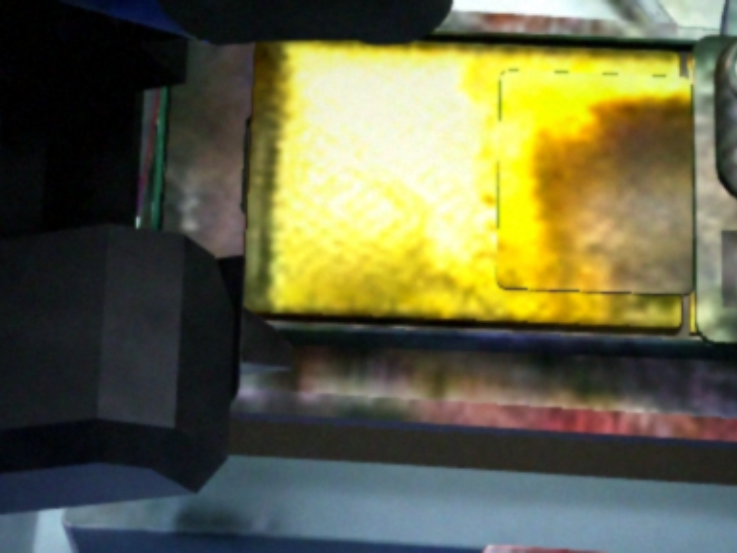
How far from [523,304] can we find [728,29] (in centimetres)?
8.0

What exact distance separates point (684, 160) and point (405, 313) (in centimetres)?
6.7

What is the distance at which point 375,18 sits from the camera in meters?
0.45

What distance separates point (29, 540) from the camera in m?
0.65

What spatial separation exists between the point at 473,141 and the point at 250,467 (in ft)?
0.27

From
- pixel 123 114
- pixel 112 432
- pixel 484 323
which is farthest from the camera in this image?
pixel 484 323

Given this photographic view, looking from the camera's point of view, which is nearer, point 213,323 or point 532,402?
point 213,323

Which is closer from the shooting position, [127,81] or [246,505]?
[127,81]

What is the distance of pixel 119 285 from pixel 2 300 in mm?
21

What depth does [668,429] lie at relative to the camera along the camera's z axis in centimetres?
56.5

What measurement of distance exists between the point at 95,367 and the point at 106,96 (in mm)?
56

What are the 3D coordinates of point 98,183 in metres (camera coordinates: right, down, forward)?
(-0.046, -0.016, 0.478)

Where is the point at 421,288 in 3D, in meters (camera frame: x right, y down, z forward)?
(0.011, 0.003, 0.569)

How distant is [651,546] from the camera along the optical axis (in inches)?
23.09

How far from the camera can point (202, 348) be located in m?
0.46

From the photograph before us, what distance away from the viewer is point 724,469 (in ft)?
1.91

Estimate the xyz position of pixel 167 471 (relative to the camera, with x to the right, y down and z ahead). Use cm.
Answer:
(-3.3, 3.2, 45.7)

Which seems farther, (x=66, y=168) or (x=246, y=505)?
(x=246, y=505)

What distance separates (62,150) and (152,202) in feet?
0.34

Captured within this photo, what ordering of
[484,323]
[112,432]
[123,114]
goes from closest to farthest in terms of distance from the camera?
[112,432]
[123,114]
[484,323]

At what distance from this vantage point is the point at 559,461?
23.01 inches

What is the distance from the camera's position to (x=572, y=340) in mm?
567

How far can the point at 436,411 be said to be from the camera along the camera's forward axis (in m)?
0.57
